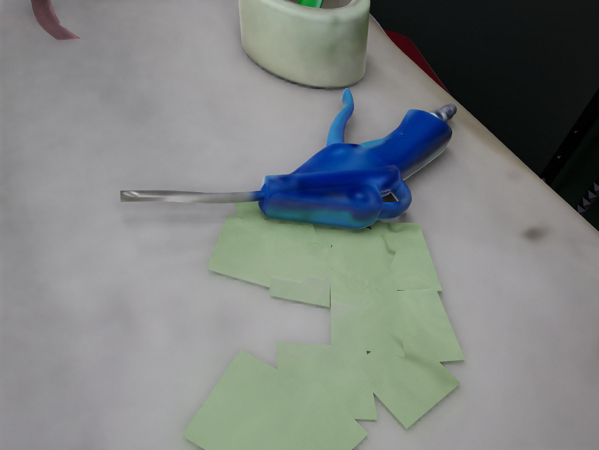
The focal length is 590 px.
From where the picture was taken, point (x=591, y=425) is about 30 cm away.
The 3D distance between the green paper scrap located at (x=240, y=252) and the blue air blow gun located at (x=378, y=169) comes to 10 cm.
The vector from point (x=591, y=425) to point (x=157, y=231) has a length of 25 cm.
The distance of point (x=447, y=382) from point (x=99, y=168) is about 23 cm.
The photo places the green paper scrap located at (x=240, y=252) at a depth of 33 cm.
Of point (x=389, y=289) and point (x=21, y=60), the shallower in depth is point (x=389, y=289).
